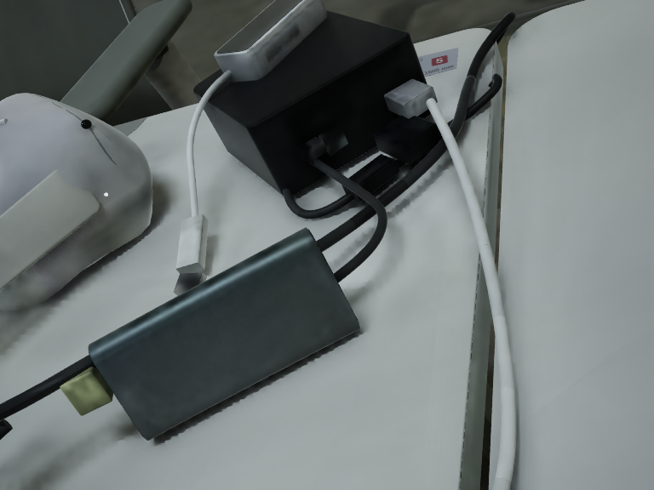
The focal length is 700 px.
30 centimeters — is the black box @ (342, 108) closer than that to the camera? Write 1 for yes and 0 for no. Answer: 0
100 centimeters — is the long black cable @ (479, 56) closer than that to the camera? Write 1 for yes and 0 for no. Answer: 1
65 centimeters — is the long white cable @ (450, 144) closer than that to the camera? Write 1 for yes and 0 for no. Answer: 1
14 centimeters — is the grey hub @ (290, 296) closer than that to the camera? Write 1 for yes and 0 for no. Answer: 0
